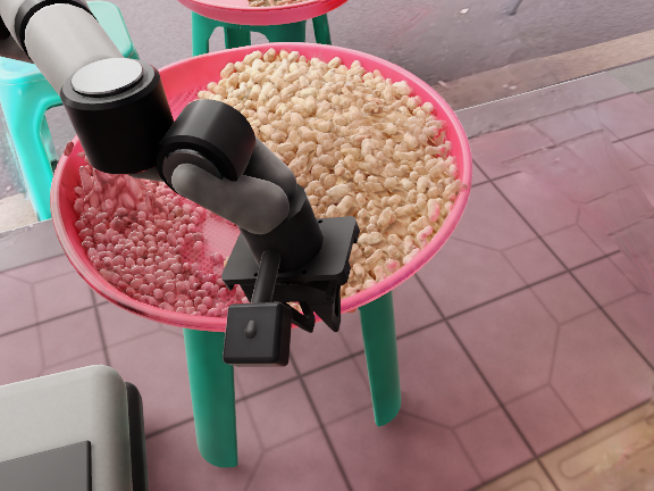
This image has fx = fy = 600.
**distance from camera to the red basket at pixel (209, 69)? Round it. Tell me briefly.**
The camera is 37 inches from the red basket at pixel (209, 69).

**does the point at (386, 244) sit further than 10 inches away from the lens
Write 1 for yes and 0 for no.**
1

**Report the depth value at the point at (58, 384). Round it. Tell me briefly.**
I'd estimate 35 inches.

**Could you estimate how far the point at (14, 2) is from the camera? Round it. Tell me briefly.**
The point at (14, 2) sits about 20 inches away.

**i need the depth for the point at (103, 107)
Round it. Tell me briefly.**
Approximately 15 inches.

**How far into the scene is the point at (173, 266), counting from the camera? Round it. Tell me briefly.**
Close to 28 inches.

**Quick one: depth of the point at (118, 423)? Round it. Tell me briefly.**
Somewhere near 35 inches.

